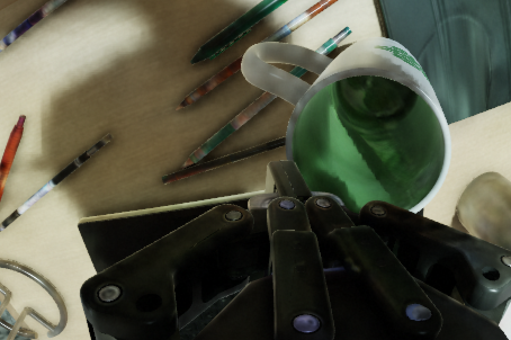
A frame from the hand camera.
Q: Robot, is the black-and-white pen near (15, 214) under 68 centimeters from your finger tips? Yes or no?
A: yes
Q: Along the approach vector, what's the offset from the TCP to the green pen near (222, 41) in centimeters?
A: 15.5
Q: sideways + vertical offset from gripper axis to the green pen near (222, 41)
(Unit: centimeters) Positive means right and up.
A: -2.1, 4.4
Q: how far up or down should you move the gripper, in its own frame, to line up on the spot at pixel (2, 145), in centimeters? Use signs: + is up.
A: -5.2
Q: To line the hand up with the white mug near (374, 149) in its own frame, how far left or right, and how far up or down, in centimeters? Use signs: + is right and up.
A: 8.8, -2.2
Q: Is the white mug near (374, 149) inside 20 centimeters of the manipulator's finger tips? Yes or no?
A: yes
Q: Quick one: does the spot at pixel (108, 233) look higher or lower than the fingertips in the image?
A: lower
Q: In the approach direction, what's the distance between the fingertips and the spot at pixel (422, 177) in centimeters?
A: 1.9
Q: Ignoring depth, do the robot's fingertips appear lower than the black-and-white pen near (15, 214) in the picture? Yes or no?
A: no
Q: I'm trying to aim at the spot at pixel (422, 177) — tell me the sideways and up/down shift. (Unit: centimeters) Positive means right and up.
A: 8.6, -1.0
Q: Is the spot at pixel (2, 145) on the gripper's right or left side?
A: left
